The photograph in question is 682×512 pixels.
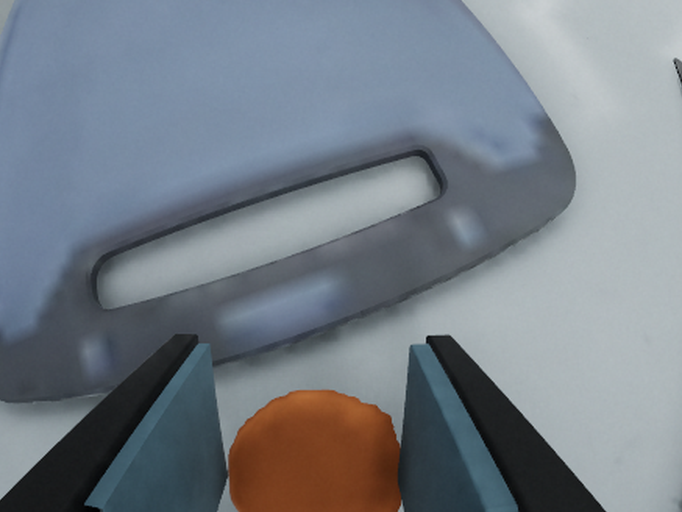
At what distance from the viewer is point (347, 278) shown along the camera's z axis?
114 millimetres

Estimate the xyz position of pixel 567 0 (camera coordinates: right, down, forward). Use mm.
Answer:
(136, -156, 190)

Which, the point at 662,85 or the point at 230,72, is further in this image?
the point at 662,85

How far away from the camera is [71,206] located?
0.122 metres

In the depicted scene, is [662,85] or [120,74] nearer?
[120,74]

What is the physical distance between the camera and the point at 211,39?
0.152 m

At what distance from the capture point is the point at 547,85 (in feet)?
0.518

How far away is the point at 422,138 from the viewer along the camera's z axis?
13.3cm

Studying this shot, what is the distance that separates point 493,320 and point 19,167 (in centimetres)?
18.5

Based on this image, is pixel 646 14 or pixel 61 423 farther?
pixel 646 14

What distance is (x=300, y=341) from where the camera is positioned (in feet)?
0.365

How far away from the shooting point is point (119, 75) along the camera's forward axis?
145 millimetres

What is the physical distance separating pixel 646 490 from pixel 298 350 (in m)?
0.129

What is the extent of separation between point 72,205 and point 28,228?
0.80 inches

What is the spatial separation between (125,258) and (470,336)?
11.2 centimetres

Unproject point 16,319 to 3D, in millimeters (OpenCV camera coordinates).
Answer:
(-108, 19, 106)

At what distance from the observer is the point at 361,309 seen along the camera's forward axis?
0.111 m
